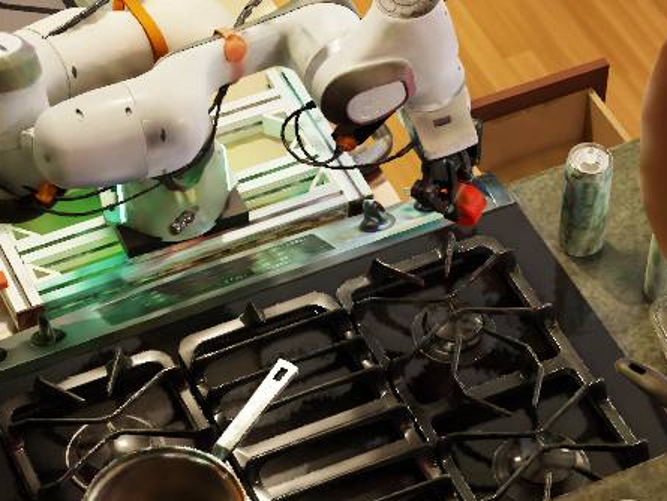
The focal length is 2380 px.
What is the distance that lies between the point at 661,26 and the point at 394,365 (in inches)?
78.35

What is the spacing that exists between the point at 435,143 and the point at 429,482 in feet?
1.261

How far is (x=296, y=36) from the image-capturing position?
8.864 ft

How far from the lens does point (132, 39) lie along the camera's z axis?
2786mm

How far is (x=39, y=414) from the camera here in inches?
111.90

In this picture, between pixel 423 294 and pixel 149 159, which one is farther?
pixel 423 294

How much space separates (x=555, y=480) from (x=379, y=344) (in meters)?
0.303

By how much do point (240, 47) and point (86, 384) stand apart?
0.461 m

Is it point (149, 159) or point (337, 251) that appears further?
point (337, 251)

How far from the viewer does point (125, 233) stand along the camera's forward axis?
3.096 m

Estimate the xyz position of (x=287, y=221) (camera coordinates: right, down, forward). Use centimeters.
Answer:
(-6.1, -3.9, 314.0)

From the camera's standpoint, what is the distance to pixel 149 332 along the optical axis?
292.9cm

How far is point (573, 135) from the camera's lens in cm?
340.3

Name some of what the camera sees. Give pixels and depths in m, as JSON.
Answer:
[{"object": "silver saucepan", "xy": [140, 476], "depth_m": 2.636}, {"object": "grate", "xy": [594, 392], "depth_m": 2.809}]

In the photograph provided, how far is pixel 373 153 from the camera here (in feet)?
10.574

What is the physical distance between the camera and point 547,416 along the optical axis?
9.311ft

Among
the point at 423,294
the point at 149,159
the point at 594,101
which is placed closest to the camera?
the point at 149,159

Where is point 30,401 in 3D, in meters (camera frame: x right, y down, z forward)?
(-0.360, 0.179, 2.822)
